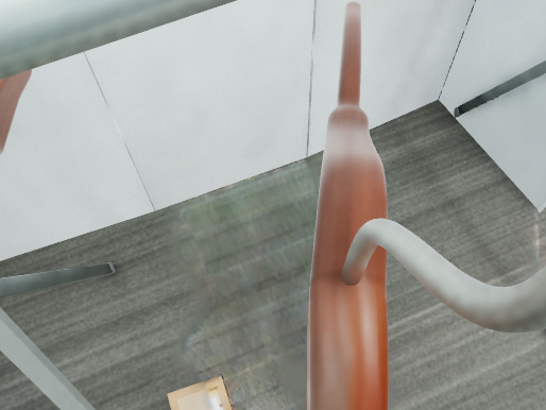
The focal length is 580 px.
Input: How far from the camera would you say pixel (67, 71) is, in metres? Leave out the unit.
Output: 1.02
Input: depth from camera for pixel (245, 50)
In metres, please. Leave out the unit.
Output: 1.12
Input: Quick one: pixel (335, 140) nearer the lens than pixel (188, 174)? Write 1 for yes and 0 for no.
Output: 1
